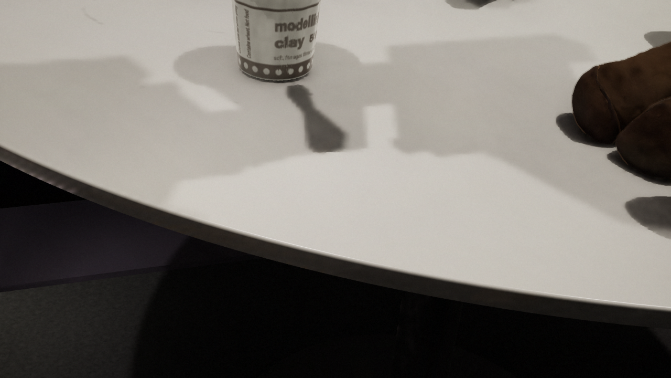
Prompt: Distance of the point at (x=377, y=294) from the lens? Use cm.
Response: 139 centimetres

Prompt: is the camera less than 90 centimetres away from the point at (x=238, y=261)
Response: no

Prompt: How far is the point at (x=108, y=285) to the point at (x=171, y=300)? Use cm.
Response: 12 centimetres

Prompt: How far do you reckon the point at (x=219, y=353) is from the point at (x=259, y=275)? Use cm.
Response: 21 centimetres

